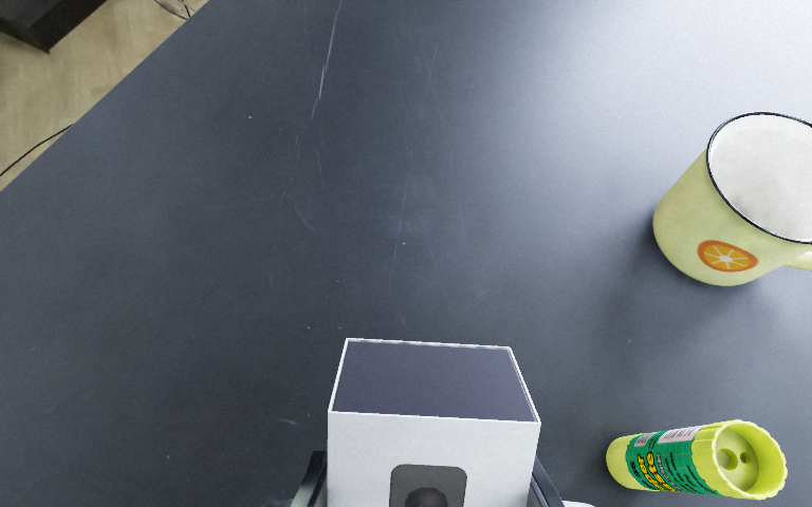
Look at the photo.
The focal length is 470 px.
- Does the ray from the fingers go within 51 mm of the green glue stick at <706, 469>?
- No.
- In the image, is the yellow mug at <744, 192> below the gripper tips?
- No.
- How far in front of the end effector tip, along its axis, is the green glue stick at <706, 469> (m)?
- Approx. 0.02 m.
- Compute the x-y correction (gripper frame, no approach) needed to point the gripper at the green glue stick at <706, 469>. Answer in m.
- 0.12 m right, 0.01 m down.
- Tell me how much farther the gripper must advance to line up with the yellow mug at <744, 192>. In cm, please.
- Approx. 19 cm.
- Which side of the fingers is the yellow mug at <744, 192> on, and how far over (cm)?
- 25 cm right.
